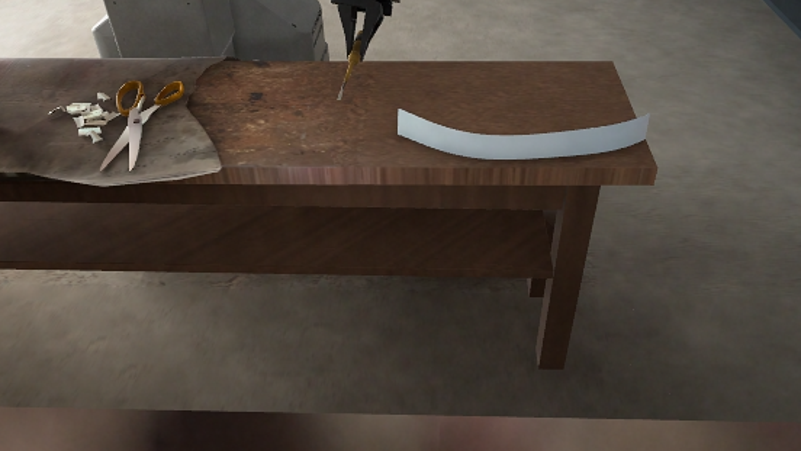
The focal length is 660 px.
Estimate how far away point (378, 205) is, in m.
0.939
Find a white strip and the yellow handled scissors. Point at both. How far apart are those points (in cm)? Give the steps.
White strip: at (584, 147), depth: about 88.0 cm
Yellow handled scissors: at (134, 119), depth: about 93.6 cm
Offset across the image: about 62.8 cm
Depth offset = 93.6 - 88.0 = 5.6 cm
Distance = sqrt(offset across the image^2 + depth offset^2) = sqrt(62.8^2 + 5.6^2) = 63.0 cm
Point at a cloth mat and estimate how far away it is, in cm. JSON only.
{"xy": [41, 87], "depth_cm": 103.2}
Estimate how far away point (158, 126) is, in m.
0.943
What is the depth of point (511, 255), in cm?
102.4
